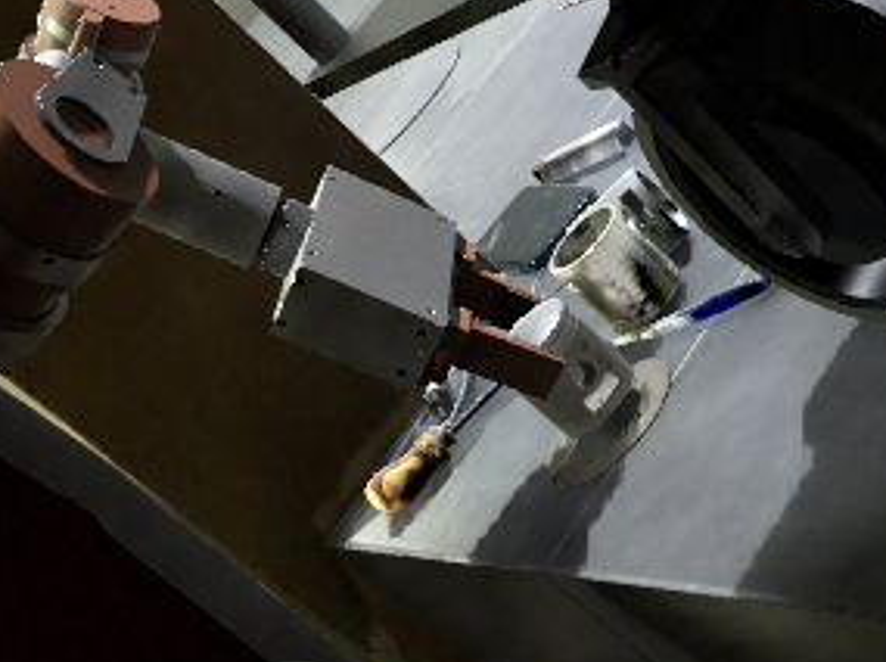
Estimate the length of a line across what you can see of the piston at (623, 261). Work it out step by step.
Physical size ≈ 5.4 cm
Endpoints: (584, 301), (646, 239)
Size in pixels = √((646 - 584)² + (301 - 239)²) = 88 px
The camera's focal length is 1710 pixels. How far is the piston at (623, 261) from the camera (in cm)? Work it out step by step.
Distance from the camera = focal length × physical size / size in pixels = 1710 × 5.4 / 88 = 104.9 cm
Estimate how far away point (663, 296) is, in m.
1.06
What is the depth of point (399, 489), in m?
1.15
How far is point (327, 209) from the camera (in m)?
0.95
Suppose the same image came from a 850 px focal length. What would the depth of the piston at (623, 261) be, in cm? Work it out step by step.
Distance from the camera = focal length × physical size / size in pixels = 850 × 5.4 / 88 = 52.2 cm
